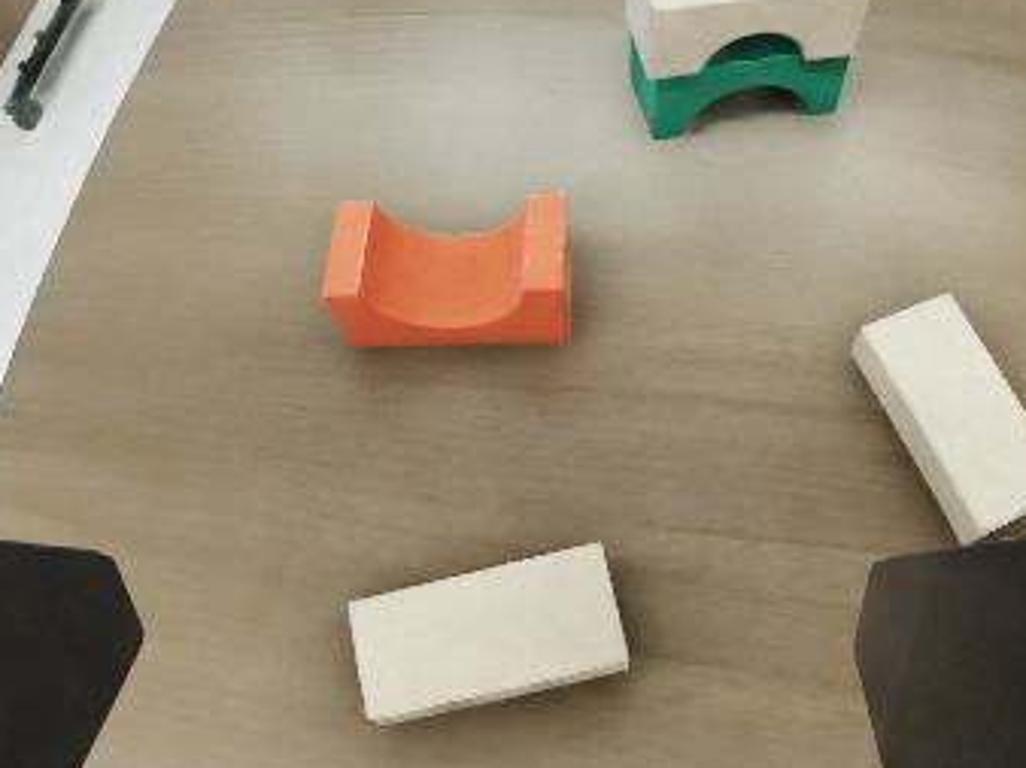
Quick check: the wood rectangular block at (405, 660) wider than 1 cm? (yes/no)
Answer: yes
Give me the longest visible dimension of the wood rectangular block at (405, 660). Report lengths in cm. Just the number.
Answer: 5.9
